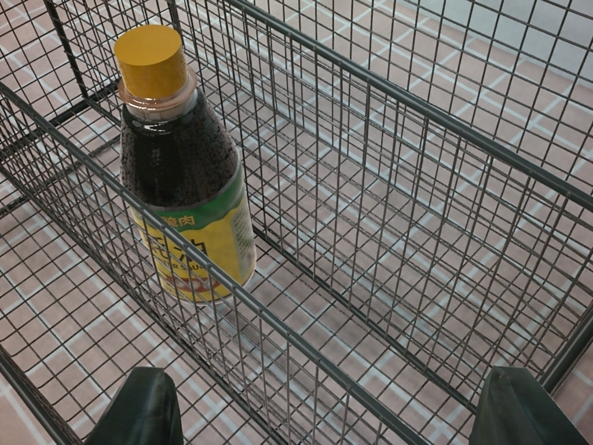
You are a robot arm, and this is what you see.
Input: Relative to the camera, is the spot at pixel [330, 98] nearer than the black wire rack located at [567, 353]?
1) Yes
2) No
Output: 2
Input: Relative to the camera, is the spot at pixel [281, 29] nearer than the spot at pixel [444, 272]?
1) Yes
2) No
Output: 1
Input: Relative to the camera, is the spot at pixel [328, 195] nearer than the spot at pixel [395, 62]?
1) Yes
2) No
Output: 1
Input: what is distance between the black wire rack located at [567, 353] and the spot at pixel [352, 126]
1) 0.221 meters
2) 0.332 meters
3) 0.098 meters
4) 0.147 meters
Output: 2
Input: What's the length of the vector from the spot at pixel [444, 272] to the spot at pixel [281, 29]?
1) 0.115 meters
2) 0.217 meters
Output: 2
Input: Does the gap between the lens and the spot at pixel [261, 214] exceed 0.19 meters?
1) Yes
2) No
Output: 1
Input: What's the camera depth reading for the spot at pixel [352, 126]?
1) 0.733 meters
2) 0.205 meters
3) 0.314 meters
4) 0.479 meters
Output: 4
